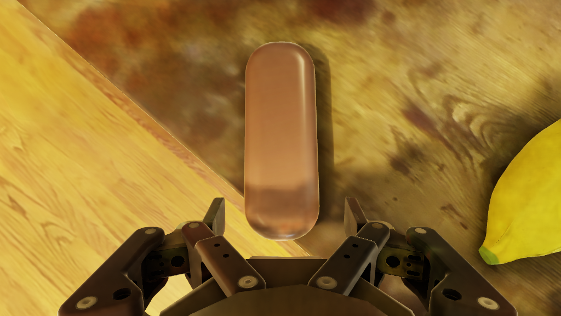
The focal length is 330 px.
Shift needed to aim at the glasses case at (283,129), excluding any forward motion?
left 0.0 inches, up 1.8 inches
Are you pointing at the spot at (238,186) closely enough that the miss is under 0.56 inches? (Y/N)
N
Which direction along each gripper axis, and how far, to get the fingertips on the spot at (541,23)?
right 8.1 inches, up 4.7 inches, forward 3.5 inches
